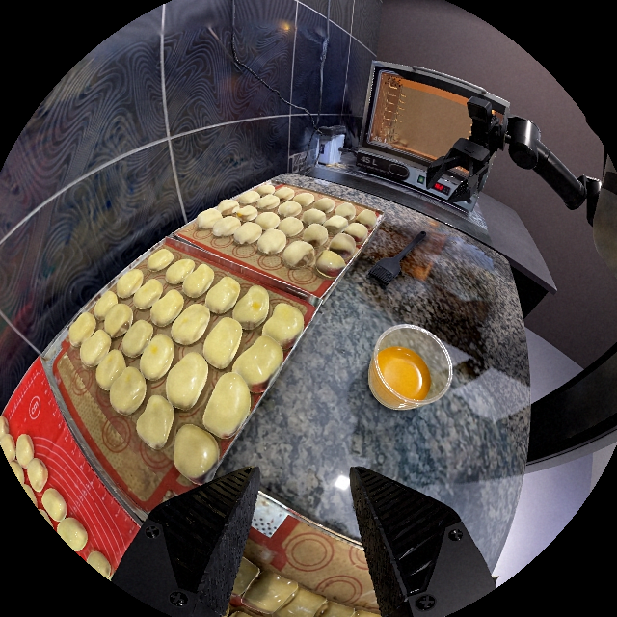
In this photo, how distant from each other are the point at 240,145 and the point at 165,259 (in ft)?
1.282

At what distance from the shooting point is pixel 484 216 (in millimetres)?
741

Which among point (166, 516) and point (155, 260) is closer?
point (166, 516)

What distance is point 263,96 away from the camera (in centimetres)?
44.9

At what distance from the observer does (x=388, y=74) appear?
47.6cm

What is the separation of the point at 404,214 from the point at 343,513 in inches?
25.23

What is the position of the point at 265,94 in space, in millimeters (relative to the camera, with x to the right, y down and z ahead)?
(-120, -599, 449)

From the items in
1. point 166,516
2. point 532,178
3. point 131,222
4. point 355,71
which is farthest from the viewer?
point 532,178

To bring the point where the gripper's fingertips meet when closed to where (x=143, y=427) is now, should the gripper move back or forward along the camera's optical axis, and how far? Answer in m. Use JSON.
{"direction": "forward", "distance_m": 0.089}

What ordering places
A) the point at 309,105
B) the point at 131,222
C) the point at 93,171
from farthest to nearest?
the point at 309,105 > the point at 131,222 > the point at 93,171

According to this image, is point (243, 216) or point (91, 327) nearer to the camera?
point (91, 327)

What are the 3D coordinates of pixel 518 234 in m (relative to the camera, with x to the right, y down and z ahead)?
(0.938, -0.330, 0.702)

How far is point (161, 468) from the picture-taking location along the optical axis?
16.9 centimetres

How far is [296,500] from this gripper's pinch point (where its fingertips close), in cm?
13.8

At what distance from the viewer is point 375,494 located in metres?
0.063

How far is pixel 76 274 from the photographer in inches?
10.89

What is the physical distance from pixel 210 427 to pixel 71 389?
9.54 inches

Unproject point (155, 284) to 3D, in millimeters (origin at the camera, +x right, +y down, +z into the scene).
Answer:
(-234, -36, 302)

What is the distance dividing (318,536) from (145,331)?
31.4 cm

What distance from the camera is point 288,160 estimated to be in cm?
71.3

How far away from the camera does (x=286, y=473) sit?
18.9cm

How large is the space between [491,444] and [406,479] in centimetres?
13.6

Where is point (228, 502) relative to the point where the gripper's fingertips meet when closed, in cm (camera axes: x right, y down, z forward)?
(-2.5, -0.9, -3.3)

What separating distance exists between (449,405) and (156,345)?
37.2 cm

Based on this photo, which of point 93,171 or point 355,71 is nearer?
point 93,171

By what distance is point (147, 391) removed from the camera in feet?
0.727

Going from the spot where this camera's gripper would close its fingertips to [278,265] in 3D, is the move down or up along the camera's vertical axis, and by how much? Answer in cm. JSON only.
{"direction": "up", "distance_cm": 14.5}
